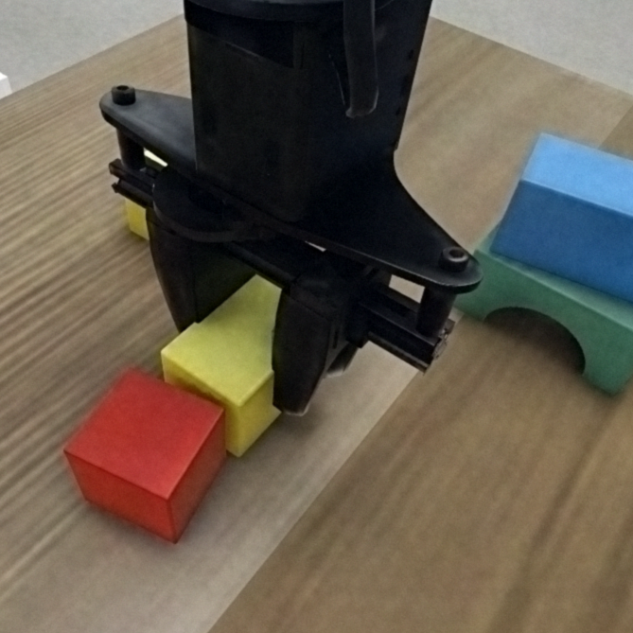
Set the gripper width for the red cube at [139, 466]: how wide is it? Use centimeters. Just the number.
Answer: 3.9
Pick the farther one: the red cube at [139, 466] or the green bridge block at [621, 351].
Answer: green bridge block
